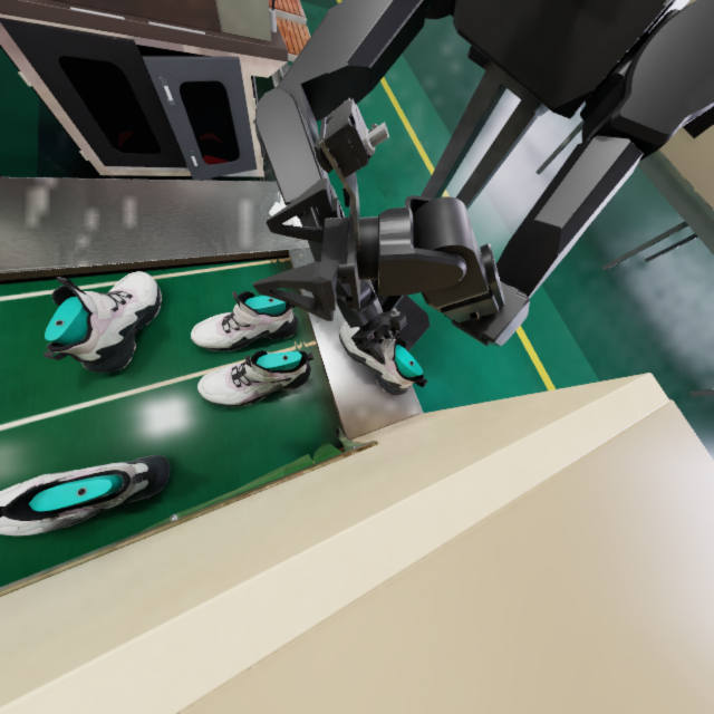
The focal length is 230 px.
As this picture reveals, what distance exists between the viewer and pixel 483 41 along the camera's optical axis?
361mm

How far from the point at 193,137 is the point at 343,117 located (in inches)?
73.22

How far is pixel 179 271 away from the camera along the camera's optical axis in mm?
653

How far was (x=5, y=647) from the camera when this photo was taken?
0.12 meters

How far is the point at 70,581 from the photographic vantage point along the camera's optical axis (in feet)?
0.64

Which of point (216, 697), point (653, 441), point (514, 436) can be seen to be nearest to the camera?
point (216, 697)

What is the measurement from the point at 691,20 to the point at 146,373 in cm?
105.0

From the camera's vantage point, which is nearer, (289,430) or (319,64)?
(319,64)

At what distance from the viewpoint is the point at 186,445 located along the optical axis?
52.2cm

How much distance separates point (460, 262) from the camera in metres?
0.20

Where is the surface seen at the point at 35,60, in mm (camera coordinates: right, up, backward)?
(-1390, 1279, -977)

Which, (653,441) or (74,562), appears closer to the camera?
(653,441)

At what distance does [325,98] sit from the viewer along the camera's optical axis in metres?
0.42

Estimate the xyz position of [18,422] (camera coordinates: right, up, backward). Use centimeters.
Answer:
(-69.8, -13.5, -46.7)

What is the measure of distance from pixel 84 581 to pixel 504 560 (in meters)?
0.32

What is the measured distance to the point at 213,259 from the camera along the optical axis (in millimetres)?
669

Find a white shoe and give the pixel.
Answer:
(78, 334)

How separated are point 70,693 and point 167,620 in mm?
30
